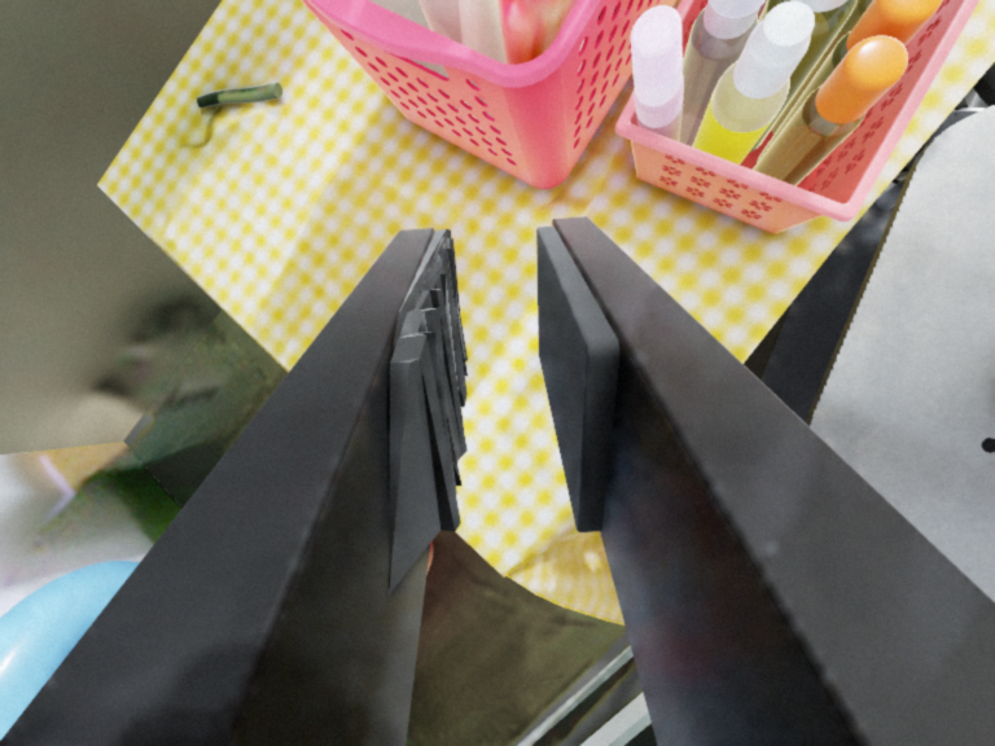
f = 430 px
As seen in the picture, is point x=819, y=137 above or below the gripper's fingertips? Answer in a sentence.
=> Point x=819, y=137 appears above the gripper's fingertips in the picture.
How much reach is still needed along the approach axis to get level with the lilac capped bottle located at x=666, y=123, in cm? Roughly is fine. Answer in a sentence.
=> Along the gripper's pointing direction, the lilac capped bottle located at x=666, y=123 lies ahead of the fingertips by 18 cm.
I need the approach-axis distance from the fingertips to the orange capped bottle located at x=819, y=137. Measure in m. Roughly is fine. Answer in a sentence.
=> The fingertips would draw level with the orange capped bottle located at x=819, y=137 after a forward move of 0.14 m.
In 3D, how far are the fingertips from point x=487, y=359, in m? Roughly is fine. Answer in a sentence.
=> Measured at the fingertips, my distance to point x=487, y=359 is 0.24 m.
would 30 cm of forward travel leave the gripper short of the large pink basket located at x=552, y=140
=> No.
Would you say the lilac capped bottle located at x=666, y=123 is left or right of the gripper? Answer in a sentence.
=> To grasp the lilac capped bottle located at x=666, y=123, the jaws have to slide right.
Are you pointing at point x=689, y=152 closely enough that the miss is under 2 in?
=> No.
